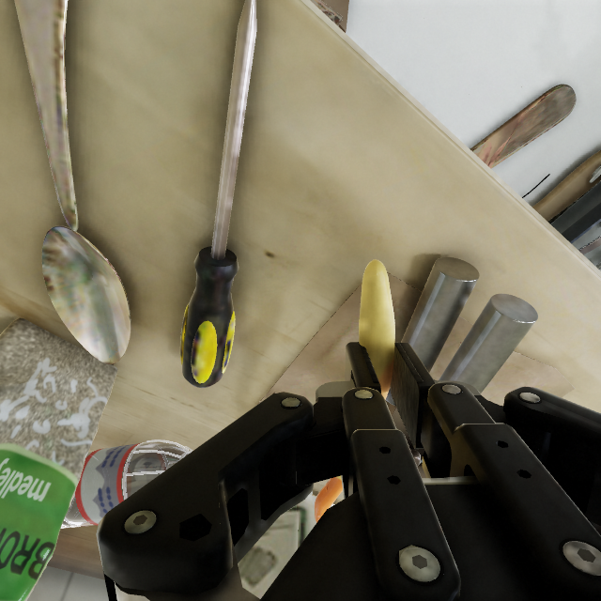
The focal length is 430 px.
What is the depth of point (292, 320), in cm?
24.9
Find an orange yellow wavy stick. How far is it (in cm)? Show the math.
Pixel: (379, 299)
Opposite edges: (358, 329), (395, 329)
Size in the image = 395 − 358 = 37 px
Physical size ≈ 1.3 cm
Depth = focal length × physical size ÷ size in the image = 430 × 1.3 ÷ 37 = 15.1 cm
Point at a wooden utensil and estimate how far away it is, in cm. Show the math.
Pixel: (567, 191)
Opposite edges: (565, 177), (581, 196)
Size in the image = √((581 − 565)² + (196 − 177)²) = 25 px
Physical size ≈ 2.3 cm
Depth = focal length × physical size ÷ size in the image = 430 × 2.3 ÷ 25 = 39.6 cm
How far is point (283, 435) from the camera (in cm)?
10.6
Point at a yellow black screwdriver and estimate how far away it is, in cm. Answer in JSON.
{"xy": [206, 341], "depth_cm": 22.2}
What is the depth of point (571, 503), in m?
0.074
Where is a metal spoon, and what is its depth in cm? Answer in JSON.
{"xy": [96, 303], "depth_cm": 24.2}
